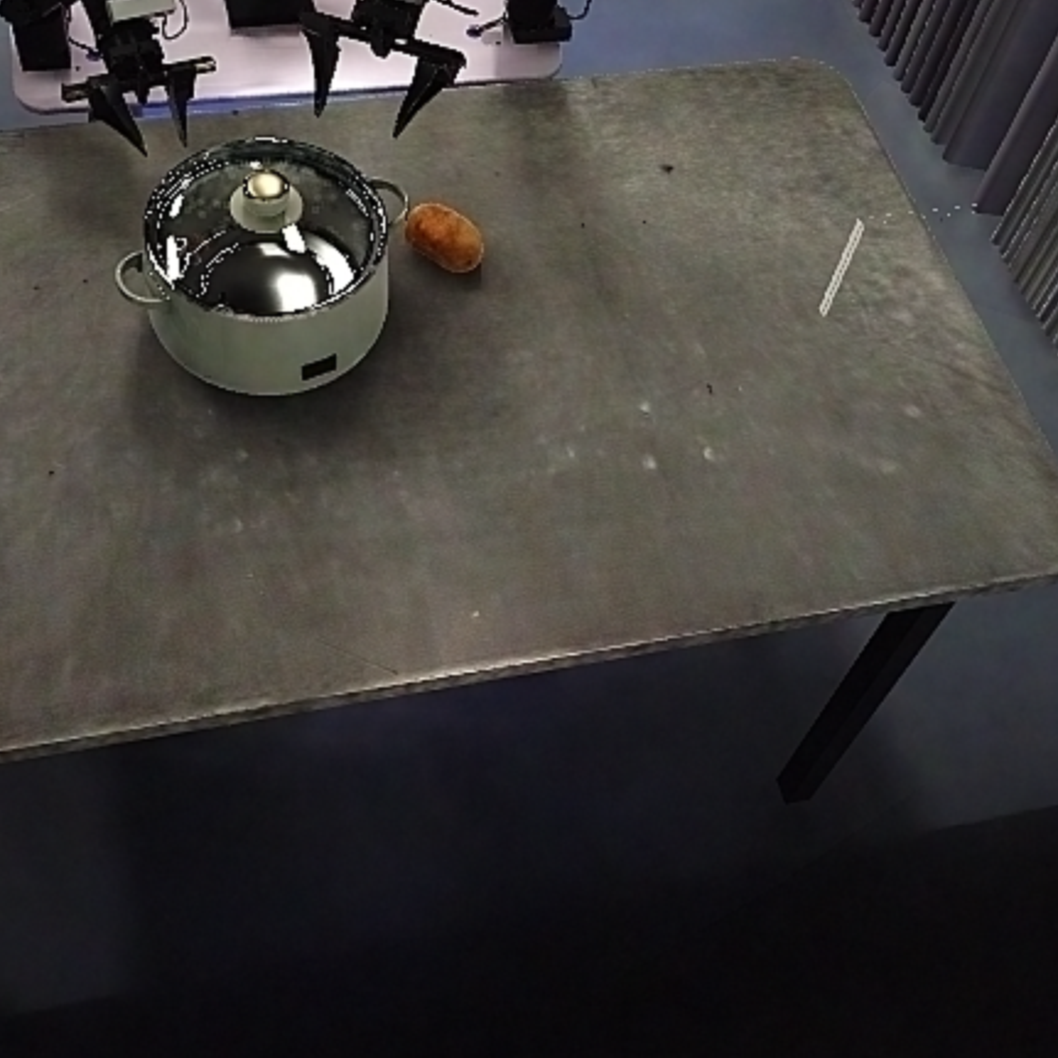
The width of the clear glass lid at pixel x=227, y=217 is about twenty-four centimetres.
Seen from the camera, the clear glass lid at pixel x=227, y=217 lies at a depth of one hundred thirty-nine centimetres.
